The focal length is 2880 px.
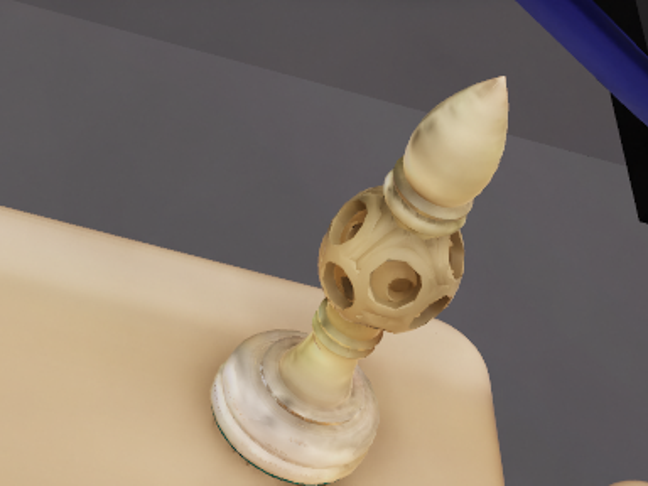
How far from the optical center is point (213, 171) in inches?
80.62

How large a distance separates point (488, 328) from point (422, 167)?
1595mm

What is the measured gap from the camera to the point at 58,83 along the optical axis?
2037 mm

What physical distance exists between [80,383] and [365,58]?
1.700 metres

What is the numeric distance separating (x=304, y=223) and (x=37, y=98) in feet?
0.685

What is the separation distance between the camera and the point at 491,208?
84.70 inches

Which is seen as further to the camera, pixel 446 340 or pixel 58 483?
pixel 446 340

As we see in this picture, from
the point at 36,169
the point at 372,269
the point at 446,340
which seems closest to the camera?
the point at 372,269

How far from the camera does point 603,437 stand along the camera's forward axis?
2045 mm

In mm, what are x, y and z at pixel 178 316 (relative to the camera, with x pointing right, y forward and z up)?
(-27, 532, -14)

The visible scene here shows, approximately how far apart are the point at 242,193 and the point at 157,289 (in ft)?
4.961

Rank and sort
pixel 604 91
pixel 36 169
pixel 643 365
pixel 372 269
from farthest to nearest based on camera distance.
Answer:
pixel 604 91 → pixel 643 365 → pixel 36 169 → pixel 372 269

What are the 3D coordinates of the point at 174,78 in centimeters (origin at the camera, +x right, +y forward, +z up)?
(-10.8, 209.3, 11.9)

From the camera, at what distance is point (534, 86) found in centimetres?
226.7

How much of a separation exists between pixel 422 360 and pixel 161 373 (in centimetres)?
5.8

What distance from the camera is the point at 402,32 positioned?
224.0cm

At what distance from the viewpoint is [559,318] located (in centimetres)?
210.6

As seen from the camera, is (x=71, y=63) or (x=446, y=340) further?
(x=71, y=63)

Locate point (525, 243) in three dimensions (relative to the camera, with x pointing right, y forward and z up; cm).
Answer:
(15.0, 214.2, -0.1)

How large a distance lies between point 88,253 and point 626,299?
1.641 metres

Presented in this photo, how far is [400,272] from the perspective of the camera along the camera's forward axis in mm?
489

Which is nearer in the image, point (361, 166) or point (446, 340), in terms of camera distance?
point (446, 340)

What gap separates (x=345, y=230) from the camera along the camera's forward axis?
496 millimetres
